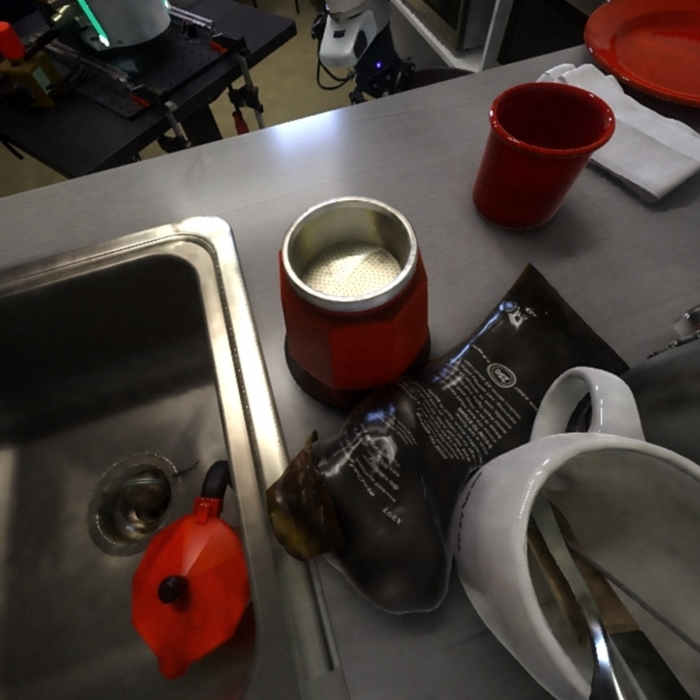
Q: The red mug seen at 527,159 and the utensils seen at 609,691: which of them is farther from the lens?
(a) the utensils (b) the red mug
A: (b)
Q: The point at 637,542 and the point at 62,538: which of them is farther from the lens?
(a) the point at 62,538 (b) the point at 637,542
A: (a)
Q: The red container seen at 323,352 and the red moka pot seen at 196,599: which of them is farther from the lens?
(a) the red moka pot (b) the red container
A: (a)
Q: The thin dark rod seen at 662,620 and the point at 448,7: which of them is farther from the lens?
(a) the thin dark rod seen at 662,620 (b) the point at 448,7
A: (b)
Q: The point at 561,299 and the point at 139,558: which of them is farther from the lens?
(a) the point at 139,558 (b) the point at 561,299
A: (a)
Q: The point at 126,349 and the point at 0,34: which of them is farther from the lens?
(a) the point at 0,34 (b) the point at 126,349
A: (a)
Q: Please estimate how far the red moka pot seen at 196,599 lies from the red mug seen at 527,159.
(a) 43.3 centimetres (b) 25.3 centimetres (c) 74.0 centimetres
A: (a)
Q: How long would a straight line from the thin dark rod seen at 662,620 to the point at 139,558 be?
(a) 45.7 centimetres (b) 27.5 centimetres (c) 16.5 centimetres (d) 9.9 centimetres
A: (a)
